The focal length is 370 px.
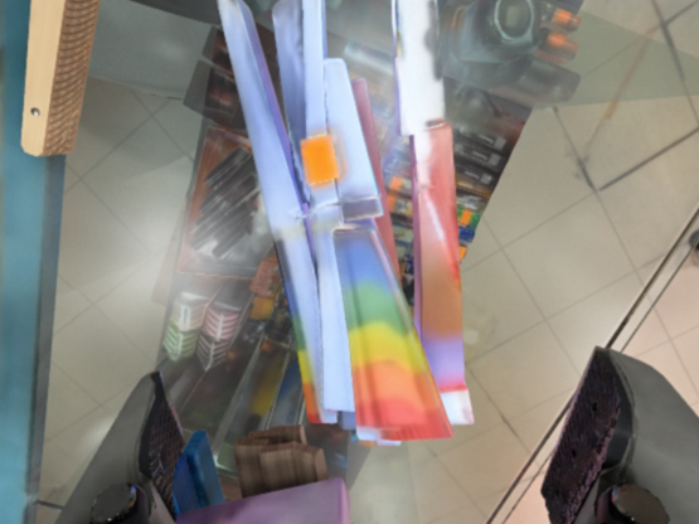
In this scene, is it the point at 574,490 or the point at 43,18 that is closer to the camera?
the point at 574,490

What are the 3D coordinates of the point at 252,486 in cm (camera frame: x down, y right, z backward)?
(14.9, -6.5, -25.0)

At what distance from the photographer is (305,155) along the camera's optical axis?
6.18 inches

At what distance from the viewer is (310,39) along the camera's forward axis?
142 mm

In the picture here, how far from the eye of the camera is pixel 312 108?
15.1 cm

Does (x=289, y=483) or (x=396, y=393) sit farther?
(x=289, y=483)

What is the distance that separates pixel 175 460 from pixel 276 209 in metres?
0.106

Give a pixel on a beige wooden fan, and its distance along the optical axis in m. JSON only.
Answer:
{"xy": [77, 11], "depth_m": 0.167}

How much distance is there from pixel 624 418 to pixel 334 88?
0.138 m

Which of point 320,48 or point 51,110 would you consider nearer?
point 320,48

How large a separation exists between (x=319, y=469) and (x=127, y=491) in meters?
0.185

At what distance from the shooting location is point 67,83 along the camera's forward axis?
0.179 metres

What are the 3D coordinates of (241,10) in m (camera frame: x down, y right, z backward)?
(-0.100, -0.043, -0.146)

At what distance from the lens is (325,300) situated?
0.591 ft

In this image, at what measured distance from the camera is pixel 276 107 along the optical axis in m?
0.169

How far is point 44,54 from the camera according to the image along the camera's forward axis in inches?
6.54

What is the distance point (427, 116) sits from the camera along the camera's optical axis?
0.175 meters

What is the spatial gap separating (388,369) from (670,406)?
0.116 meters
